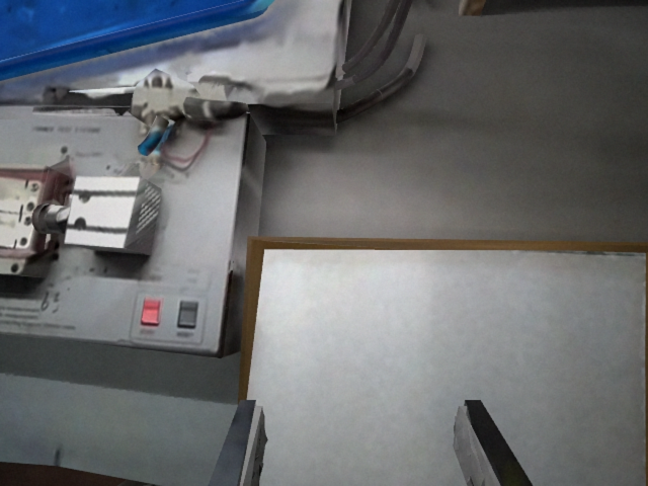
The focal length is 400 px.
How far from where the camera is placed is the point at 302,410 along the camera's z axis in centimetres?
26.8

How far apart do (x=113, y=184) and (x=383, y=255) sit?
19.3 centimetres

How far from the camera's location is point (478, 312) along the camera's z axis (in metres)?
0.27

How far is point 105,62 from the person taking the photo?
0.33 meters

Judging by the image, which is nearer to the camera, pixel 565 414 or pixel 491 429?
pixel 491 429

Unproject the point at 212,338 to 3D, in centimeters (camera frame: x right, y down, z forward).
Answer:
(-7.8, 6.6, 27.5)

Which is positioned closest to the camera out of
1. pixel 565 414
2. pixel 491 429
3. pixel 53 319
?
pixel 491 429

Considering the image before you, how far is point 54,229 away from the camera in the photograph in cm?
27.8

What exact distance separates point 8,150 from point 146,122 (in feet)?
0.40

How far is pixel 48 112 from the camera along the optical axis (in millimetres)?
333

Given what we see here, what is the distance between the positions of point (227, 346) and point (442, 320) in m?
0.15

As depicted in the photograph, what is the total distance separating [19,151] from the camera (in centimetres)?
32.2

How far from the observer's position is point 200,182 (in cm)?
30.0

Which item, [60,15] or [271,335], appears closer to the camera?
[271,335]

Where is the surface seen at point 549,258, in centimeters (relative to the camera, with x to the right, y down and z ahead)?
(15.4, 1.1, 27.1)

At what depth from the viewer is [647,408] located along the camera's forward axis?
0.25 metres

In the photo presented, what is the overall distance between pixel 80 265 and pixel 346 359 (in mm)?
209
